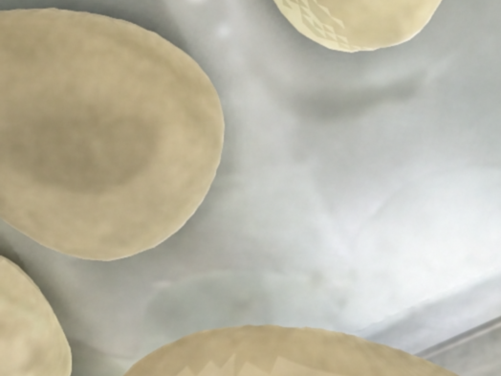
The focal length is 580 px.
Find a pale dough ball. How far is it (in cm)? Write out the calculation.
Position in the image: (119, 189)
Edges: (112, 18), (112, 259)
Size in pixels = 259 - 18 = 241 px
Physical size: about 5.7 cm
Depth = focal length * physical size / size in pixels = 580 * 5.7 / 241 = 13.7 cm
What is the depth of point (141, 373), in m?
0.09
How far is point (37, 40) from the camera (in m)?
0.12
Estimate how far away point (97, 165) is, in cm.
12.5
